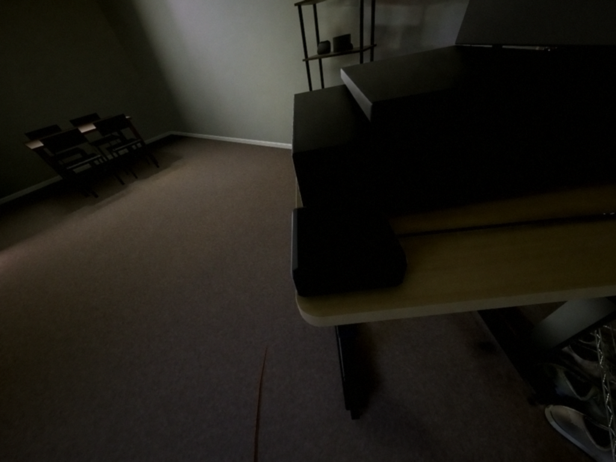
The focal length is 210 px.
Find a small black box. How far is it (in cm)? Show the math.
Pixel: (329, 249)
Edges: (291, 252), (398, 240)
Apparent size = sqrt((398 - 291)^2 + (252 - 240)^2) = 108 px
Real size: about 10.6 cm
Distance from the camera = focal length * real size / apparent size = 210 * 10.6 / 108 = 20.6 cm
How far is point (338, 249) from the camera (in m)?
0.207
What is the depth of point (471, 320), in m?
1.126
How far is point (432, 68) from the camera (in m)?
0.316
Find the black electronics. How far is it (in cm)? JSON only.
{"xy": [389, 101], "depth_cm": 22.9}
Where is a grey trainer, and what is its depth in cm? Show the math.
Pixel: (556, 415)
Edges: (573, 442), (591, 419)
Apparent size = sqrt((591 - 573)^2 + (442 - 419)^2) = 29 px
Real size: about 10.9 cm
Distance from the camera = focal length * real size / apparent size = 210 * 10.9 / 29 = 78.9 cm
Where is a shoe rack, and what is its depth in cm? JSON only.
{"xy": [605, 369], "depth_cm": 79.3}
